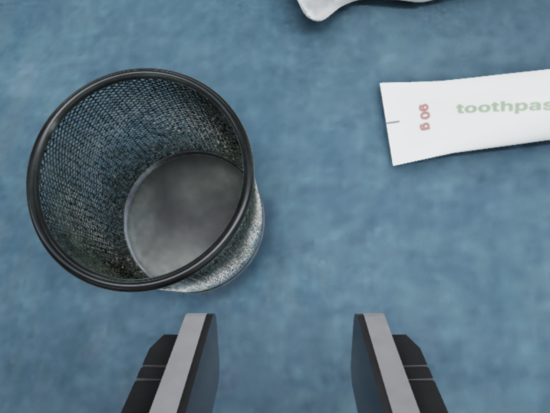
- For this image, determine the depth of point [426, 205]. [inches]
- Estimated at 10.7 inches.
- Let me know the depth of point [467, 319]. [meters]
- Approximately 0.255 meters.
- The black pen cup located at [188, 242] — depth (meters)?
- About 0.265 meters.
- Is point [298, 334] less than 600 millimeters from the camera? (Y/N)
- Y
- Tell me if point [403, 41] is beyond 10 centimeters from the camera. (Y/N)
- Y
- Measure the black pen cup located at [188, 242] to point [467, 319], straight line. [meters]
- approx 0.164 meters
